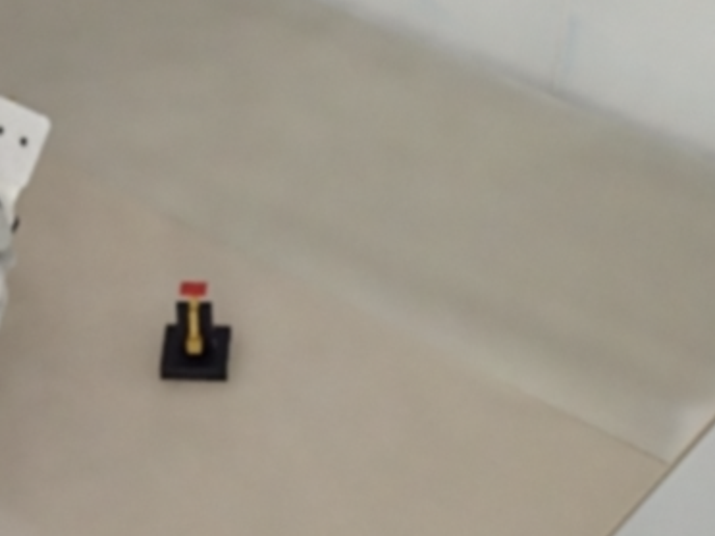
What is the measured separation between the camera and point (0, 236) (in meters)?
1.182

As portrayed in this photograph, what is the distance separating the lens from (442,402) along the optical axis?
1.311 m

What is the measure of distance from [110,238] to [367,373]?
290 mm

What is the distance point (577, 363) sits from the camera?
134.3 cm

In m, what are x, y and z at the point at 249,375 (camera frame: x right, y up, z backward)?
(-0.089, -0.088, -1.328)

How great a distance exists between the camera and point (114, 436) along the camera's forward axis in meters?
1.266

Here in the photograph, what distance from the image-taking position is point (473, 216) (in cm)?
151.1

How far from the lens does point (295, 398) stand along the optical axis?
130.8 centimetres

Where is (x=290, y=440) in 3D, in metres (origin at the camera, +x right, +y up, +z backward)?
(-0.053, -0.136, -1.270)

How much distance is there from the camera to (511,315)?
139.5cm

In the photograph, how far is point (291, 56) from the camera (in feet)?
5.670

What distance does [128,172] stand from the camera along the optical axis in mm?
1545

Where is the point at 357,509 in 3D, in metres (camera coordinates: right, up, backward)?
(0.000, -0.183, -1.214)
